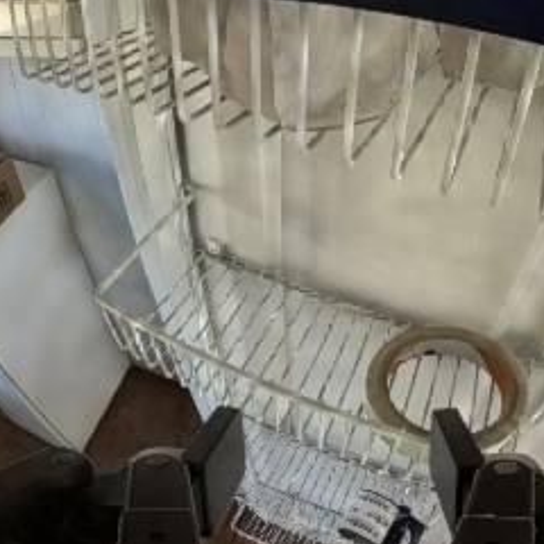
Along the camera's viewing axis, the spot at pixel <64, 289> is 112.2 cm out.
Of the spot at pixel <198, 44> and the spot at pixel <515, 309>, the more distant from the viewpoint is the spot at pixel <515, 309>.
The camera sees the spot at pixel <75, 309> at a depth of 118.6 cm.
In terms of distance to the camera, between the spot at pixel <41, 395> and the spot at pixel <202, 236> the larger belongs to the spot at pixel <41, 395>.
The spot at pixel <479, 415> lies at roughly 38.5 cm from the camera.
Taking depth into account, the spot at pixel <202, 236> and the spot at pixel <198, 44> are 25.1 cm apart.
